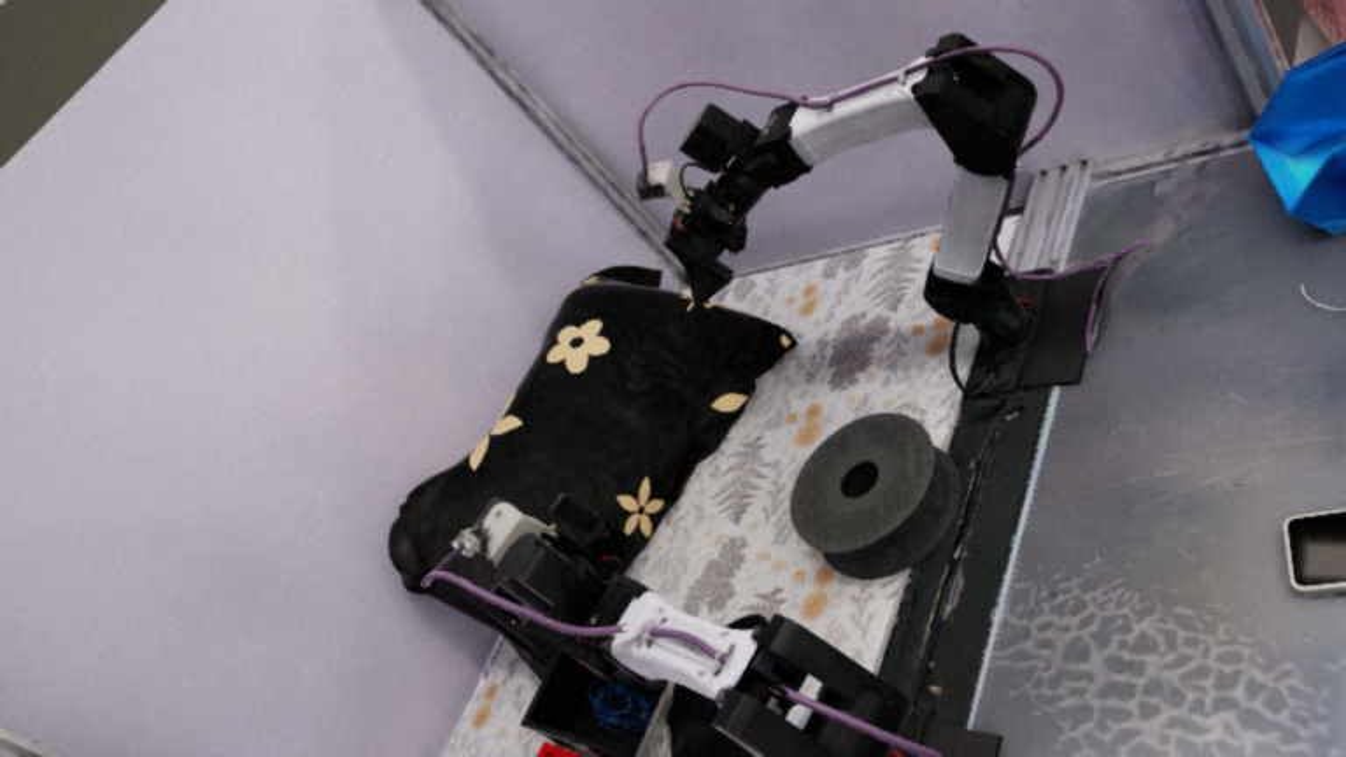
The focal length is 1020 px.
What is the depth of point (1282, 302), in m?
1.095
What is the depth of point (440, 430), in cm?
163.3
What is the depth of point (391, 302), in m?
1.594
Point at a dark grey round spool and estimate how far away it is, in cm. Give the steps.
Location: (885, 491)
Endpoints: (821, 551), (932, 440)
Apparent size = sqrt((932 - 821)**2 + (551 - 440)**2) = 157 px
Real size ~ 18.6 cm
Depth = focal length * real size / apparent size = 1020 * 18.6 / 157 = 120.8 cm
